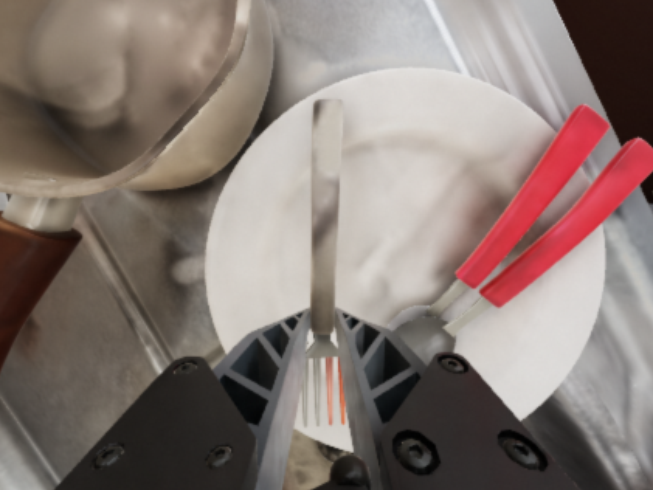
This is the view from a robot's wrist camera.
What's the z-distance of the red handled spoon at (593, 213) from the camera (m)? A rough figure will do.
About 0.12 metres.
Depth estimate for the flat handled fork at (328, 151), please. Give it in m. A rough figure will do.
The flat handled fork at (328, 151) sits about 0.10 metres away.
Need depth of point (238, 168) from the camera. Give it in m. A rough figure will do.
Approximately 0.13 metres.
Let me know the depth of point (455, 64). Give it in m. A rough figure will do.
Approximately 0.15 metres.
